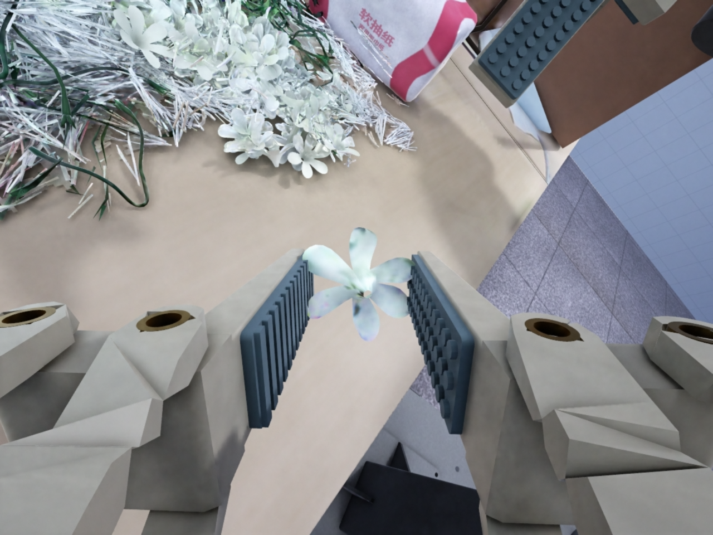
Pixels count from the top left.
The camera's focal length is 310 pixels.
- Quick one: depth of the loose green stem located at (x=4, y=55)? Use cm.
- ~13.7 centimeters
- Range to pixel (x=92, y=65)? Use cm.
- ~17.5 centimeters
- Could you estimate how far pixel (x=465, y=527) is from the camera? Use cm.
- ~38.1 centimeters
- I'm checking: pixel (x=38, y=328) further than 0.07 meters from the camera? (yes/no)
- no
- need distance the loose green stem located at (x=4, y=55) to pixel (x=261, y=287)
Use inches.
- ~7.2 inches
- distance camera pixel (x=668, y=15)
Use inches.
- ~15.0 inches
